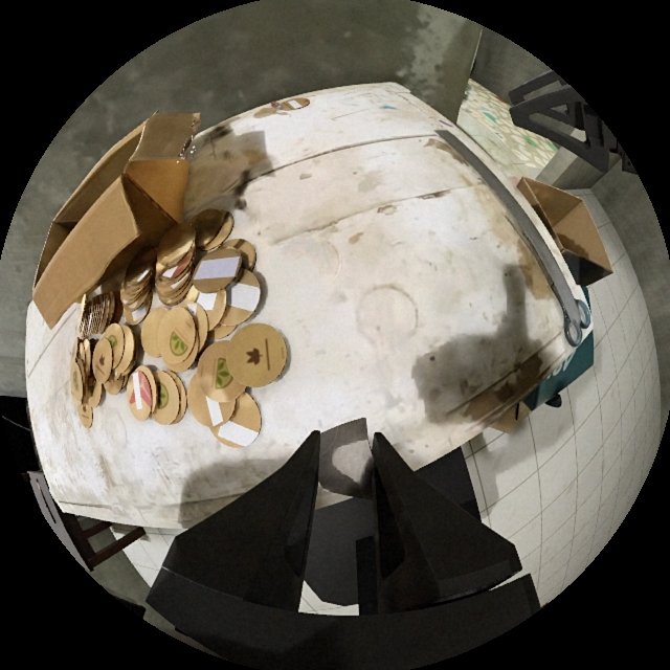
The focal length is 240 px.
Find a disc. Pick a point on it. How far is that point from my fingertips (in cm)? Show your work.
Where the fingertips would meet: pixel (346, 441), depth ≈ 9.8 cm
Disc: pixel (268, 359), depth ≈ 19.0 cm
Forward = object depth - fingertip depth = 19.0 - 9.8 = 9.2 cm
Right of the fingertips ≈ -6.0 cm
Down from the fingertips ≈ -2.7 cm
Straight-line distance = √(forward² + right² + down²) = √(9.2² + (-6.0)² + (-2.7)²) = 11.3 cm
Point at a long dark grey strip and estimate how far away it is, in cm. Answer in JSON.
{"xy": [485, 169], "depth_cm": 22.2}
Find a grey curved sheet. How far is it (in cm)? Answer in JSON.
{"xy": [348, 458], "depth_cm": 9.2}
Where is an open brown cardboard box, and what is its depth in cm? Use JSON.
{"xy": [97, 247], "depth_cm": 13.9}
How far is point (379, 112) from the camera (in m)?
0.254
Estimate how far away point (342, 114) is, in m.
0.255
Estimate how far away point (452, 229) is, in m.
0.210
